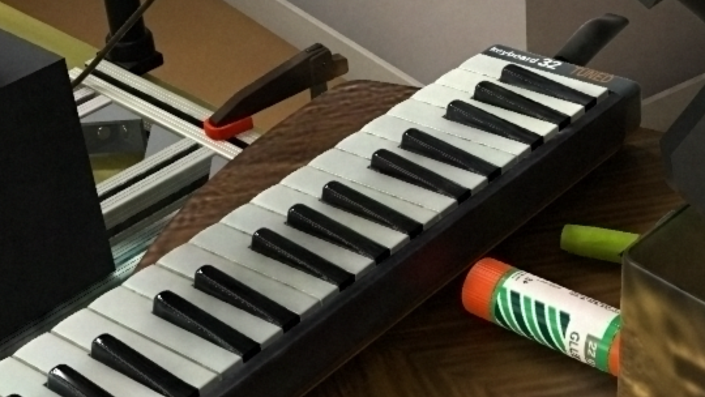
Prompt: How far away from the viewer does point (191, 289) sit?
Response: The camera is 24.9 inches from point (191, 289).

Prompt: How far away from the viewer does the glue stick at (516, 308) sit?
Response: The camera is 24.8 inches from the glue stick at (516, 308).

Prompt: How far away from the viewer does point (122, 77) sit?
Response: The camera is 48.9 inches from point (122, 77).

